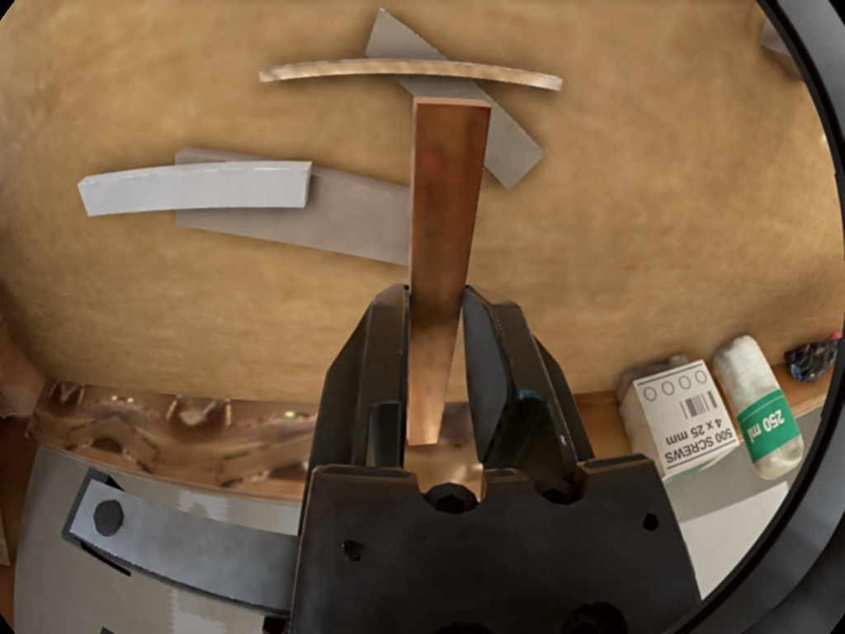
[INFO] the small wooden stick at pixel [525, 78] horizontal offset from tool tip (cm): 3.3 to the right
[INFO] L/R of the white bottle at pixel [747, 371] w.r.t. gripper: right
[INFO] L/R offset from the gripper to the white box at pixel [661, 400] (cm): 20.1 to the right
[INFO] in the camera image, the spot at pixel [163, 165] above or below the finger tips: above
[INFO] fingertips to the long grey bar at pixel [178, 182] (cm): 12.3
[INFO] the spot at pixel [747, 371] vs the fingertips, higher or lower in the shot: lower
